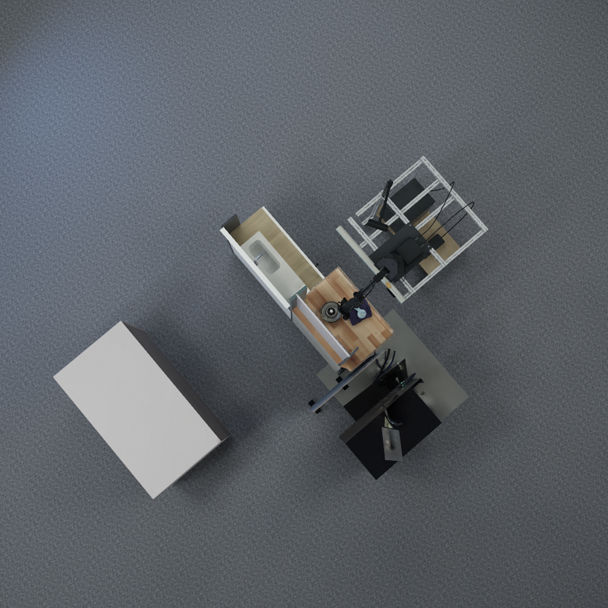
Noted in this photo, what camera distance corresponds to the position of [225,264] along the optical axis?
452.5 centimetres

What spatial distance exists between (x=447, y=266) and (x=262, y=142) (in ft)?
3.94

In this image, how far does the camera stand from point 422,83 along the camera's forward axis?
4.64 metres

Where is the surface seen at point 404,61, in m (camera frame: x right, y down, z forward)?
(0.552, -1.331, 4.650)

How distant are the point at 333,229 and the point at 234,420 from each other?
114.6 cm

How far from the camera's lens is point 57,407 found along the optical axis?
4439 millimetres

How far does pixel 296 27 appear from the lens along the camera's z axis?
466.4cm

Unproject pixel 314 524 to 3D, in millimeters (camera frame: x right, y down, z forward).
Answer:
(57, 1143, 4391)

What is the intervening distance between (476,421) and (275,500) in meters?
1.13

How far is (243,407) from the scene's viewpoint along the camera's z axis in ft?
14.60

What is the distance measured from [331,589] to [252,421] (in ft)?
3.12

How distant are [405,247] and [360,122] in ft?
3.44

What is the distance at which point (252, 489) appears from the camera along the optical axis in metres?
4.41

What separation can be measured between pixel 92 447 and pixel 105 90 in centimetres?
192.3

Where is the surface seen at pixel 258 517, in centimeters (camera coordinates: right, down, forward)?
(-23.5, 110.6, 439.2)

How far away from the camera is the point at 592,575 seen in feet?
14.37

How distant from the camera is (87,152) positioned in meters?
4.58

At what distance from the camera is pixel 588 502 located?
4417 millimetres
